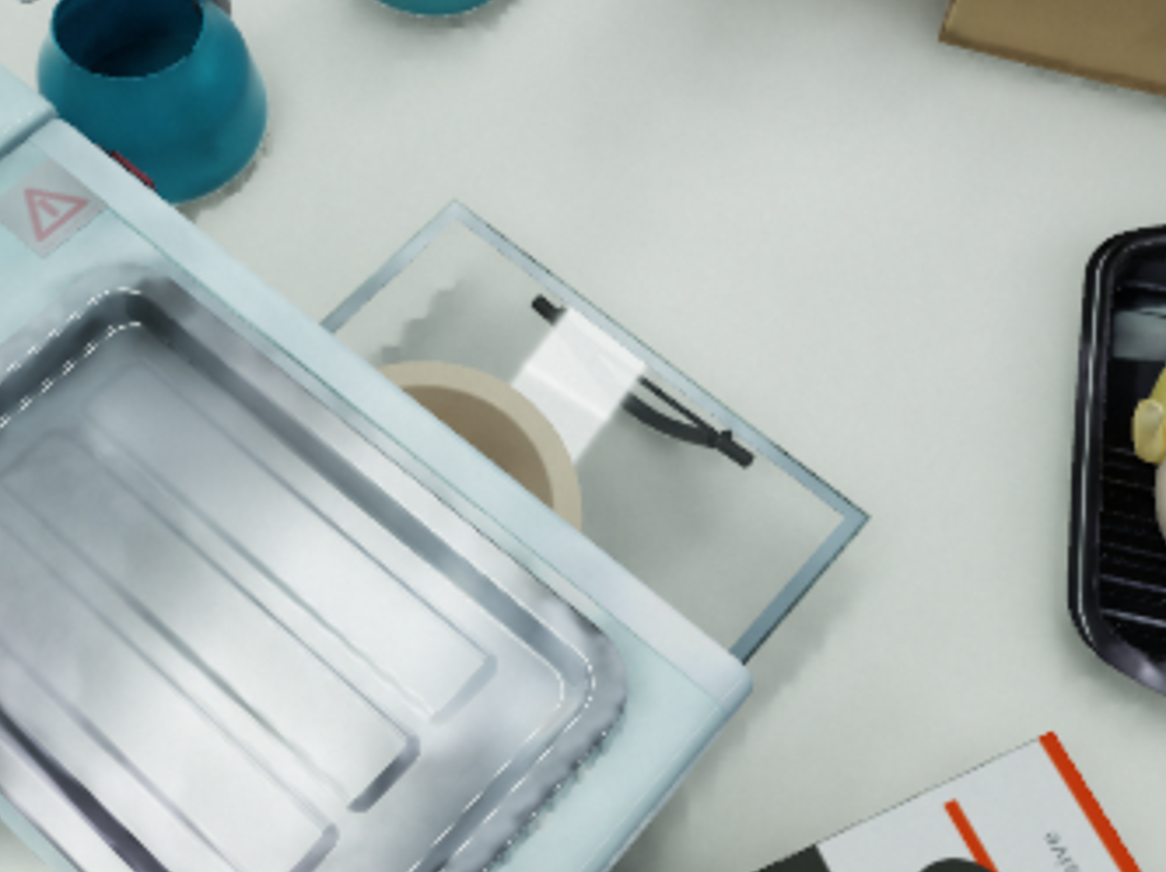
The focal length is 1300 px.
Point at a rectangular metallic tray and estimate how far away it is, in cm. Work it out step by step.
Location: (341, 716)
Opposite edges: (25, 818), (388, 455)
Size in the image = sqrt((388 - 25)**2 + (818 - 455)**2) = 513 px
Actual size ~ 15.0 cm
Depth = focal length * actual size / size in the image = 1300 * 15.0 / 513 = 38.0 cm
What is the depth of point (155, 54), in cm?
73.0
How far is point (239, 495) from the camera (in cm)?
41.3
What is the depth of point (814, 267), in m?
0.683
